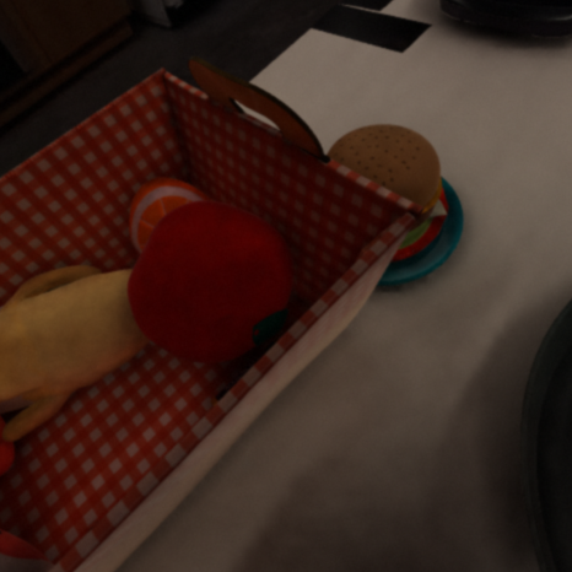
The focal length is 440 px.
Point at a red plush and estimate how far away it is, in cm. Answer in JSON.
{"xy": [185, 282], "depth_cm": 19.0}
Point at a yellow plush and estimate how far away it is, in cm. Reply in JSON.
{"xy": [63, 351], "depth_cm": 21.3}
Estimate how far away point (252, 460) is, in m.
0.219
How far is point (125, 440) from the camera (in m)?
0.228
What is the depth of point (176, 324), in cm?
19.2
